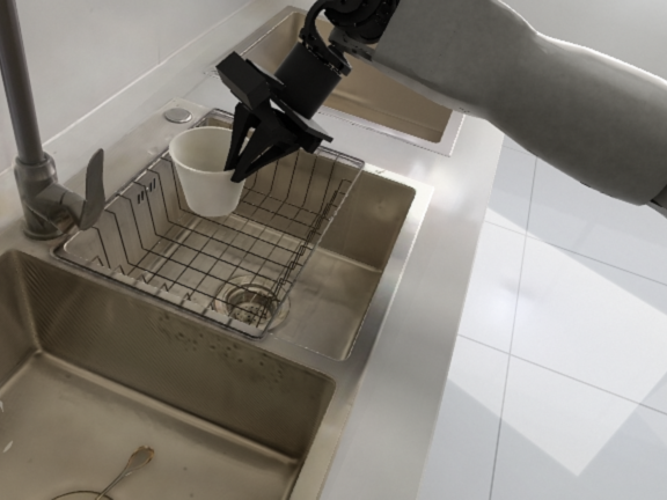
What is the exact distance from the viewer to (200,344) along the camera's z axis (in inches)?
24.29

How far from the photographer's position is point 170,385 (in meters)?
0.692

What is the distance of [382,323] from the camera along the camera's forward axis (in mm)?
641

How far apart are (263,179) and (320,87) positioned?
37.4 centimetres

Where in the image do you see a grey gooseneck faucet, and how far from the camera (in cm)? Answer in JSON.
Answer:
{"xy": [72, 215], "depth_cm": 59.8}

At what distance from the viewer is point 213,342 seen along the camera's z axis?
23.88 inches

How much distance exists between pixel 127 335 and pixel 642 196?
539 millimetres

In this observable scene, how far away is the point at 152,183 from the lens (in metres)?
0.787

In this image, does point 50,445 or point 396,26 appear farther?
point 50,445

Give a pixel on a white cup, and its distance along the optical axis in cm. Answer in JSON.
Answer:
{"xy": [214, 191], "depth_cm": 62.5}

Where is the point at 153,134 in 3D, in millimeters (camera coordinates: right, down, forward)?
(-256, -164, 820)

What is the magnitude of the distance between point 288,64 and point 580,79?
0.265 metres

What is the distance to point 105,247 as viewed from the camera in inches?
28.69

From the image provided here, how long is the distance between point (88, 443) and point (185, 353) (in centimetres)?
15.7

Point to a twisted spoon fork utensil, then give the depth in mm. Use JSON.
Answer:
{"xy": [134, 460], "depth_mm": 649}

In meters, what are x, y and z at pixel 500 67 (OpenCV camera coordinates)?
(0.143, -0.156, 0.495)

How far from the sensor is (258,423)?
2.224ft

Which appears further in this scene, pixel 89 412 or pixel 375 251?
pixel 375 251

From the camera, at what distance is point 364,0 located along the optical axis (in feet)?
1.738
